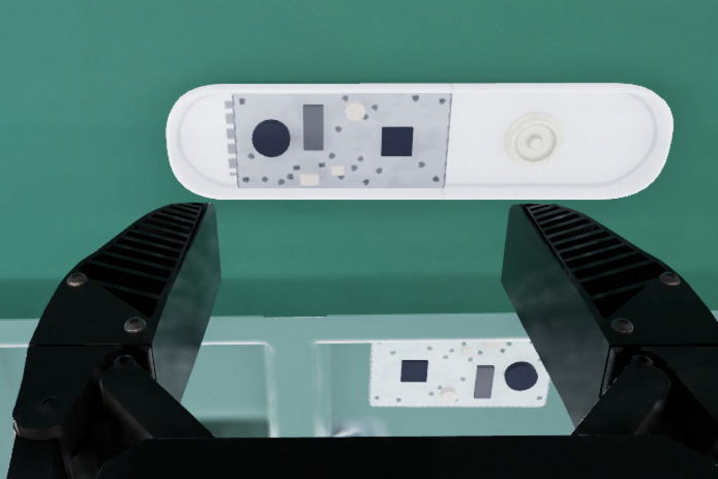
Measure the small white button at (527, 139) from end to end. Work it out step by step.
Actual size ≈ 1.9 cm
Endpoints: (502, 139), (563, 139)
Apparent size = 563 - 502 = 61 px
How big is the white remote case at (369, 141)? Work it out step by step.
Actual size ≈ 15.6 cm
Endpoints: (166, 141), (671, 141)
Apparent size = 671 - 166 = 505 px
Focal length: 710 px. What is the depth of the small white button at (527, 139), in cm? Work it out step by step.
Distance from the camera = focal length × actual size / apparent size = 710 × 1.9 / 61 = 22.1 cm
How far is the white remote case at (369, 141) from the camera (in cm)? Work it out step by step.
Distance from the camera = focal length × actual size / apparent size = 710 × 15.6 / 505 = 21.9 cm
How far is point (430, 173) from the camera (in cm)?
22.4
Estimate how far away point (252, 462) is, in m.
0.09
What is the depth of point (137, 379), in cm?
11.8
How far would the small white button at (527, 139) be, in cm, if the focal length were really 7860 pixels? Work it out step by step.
Distance from the camera = focal length × actual size / apparent size = 7860 × 1.9 / 61 = 244.8 cm
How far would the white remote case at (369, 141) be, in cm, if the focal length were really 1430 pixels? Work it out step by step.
Distance from the camera = focal length × actual size / apparent size = 1430 × 15.6 / 505 = 44.2 cm
